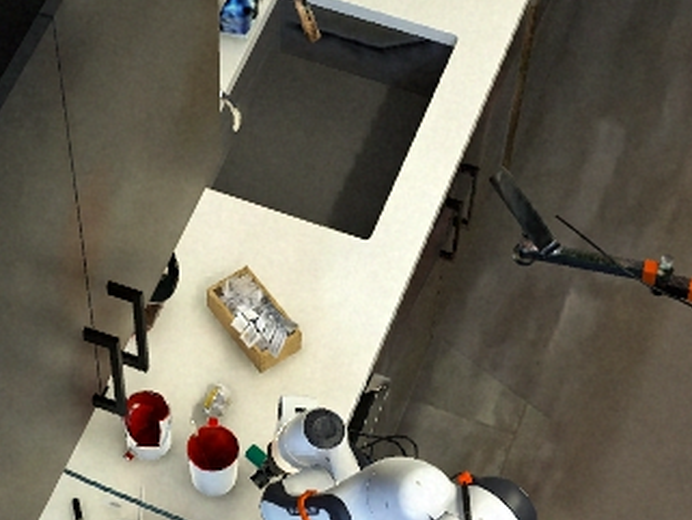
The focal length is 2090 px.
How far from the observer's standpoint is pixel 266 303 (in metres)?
3.815

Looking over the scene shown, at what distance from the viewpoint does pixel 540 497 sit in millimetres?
4652

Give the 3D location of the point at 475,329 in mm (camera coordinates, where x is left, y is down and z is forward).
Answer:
(-298, 160, 4880)

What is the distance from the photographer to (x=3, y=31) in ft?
7.665

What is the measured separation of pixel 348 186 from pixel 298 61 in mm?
339

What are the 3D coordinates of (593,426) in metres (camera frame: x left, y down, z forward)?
(-0.556, 0.374, 4.754)

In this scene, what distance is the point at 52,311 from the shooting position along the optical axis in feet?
8.886

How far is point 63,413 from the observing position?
9.568ft

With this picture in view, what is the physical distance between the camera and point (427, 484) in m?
3.030

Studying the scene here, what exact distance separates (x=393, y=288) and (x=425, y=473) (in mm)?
910

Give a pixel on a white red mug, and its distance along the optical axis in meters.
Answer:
(147,445), 3.705 meters

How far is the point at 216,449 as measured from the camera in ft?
12.052

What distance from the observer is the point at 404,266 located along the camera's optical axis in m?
3.938
